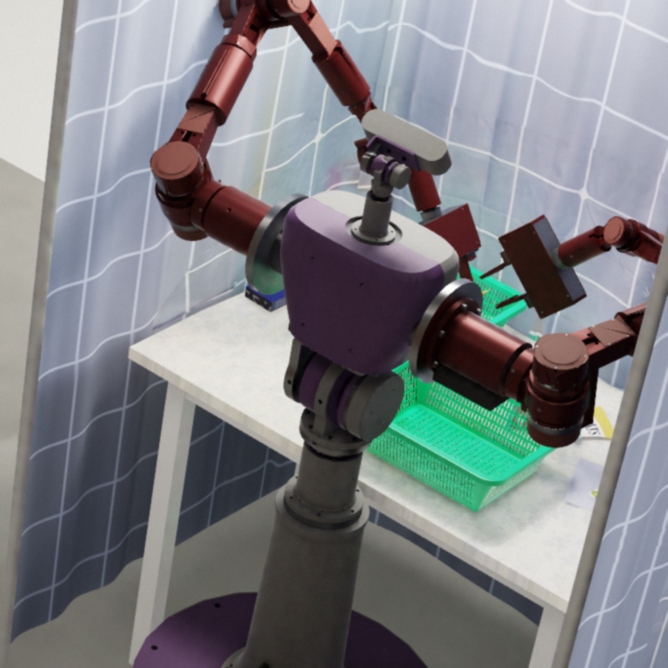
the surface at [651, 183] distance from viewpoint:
4.4 m
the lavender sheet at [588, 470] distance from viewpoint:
4.3 m
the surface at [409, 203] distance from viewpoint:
4.8 m
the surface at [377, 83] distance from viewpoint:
4.7 m
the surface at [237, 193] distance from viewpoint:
4.0 m
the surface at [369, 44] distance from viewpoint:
4.6 m
